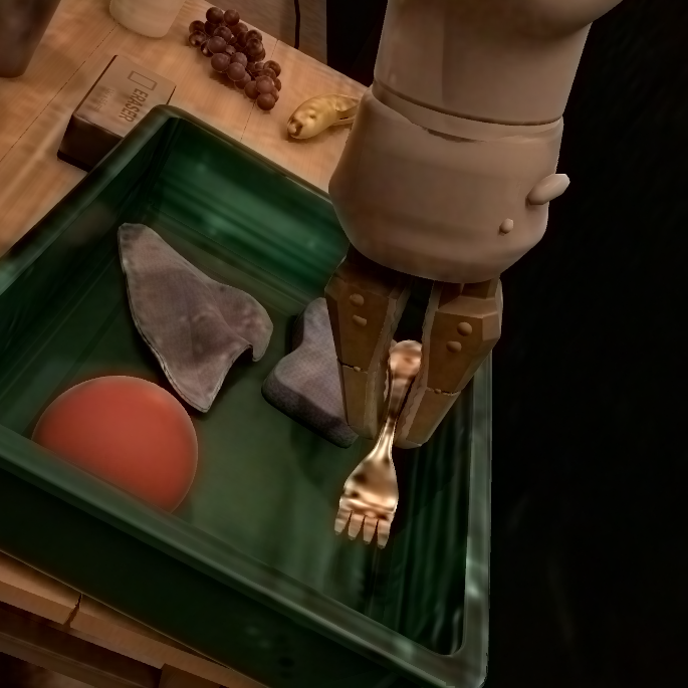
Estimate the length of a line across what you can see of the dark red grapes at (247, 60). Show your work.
Actual size: about 10.3 cm
Opposite edges: (205, 22), (280, 90)
Size in the image = sqrt((280 - 205)^2 + (90 - 22)^2) = 101 px
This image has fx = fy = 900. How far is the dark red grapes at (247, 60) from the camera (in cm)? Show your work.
Distance from the camera = focal length * actual size / size in the image = 900 * 10.3 / 101 = 91.8 cm
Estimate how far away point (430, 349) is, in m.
0.406
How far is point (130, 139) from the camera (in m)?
0.546
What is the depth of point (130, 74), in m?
0.704
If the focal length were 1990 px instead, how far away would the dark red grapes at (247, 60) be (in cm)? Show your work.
Distance from the camera = focal length * actual size / size in the image = 1990 * 10.3 / 101 = 202.9 cm
